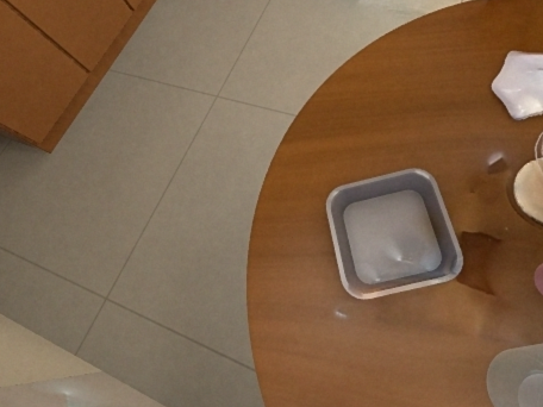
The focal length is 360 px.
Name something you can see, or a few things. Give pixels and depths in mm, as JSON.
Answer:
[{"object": "grey plastic container", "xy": [393, 220], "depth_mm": 335}, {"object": "round cream-colored disc", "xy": [531, 201], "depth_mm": 298}]

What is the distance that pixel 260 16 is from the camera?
4.967ft

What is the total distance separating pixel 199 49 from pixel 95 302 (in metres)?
1.038

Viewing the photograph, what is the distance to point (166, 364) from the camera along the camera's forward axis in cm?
116.5

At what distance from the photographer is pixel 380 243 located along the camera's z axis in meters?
0.333

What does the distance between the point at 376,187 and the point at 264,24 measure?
1385 millimetres

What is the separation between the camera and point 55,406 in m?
0.932

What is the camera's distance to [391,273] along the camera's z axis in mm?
322

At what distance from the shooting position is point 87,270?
1.349 m

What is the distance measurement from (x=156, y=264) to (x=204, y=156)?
401 millimetres

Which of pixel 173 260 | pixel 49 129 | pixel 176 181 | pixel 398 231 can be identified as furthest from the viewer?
pixel 49 129

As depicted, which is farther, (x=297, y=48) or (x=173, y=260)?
(x=297, y=48)

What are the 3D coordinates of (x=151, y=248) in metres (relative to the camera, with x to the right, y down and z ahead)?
(-0.387, 0.139, 1.304)

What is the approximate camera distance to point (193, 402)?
3.631 ft

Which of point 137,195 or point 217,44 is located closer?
point 137,195

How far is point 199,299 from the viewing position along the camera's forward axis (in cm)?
119.6

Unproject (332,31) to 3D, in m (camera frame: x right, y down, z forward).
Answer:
(0.251, -0.701, 1.377)

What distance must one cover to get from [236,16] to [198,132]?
0.588 m
